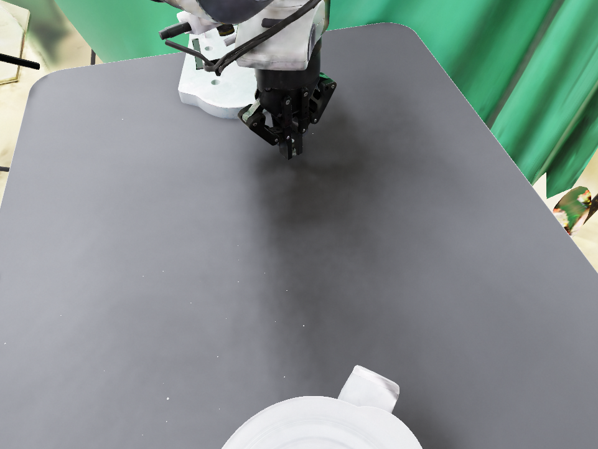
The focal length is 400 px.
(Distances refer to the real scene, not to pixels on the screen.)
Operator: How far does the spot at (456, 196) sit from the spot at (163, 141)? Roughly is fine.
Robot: About 17 inches
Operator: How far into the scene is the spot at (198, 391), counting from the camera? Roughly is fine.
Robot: About 15 inches
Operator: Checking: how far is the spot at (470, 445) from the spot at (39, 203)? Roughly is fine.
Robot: About 22 inches
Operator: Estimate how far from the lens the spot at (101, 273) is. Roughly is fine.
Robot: About 18 inches
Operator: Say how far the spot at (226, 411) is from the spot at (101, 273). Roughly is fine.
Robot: About 9 inches
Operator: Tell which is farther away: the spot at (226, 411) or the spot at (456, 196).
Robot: The spot at (456, 196)
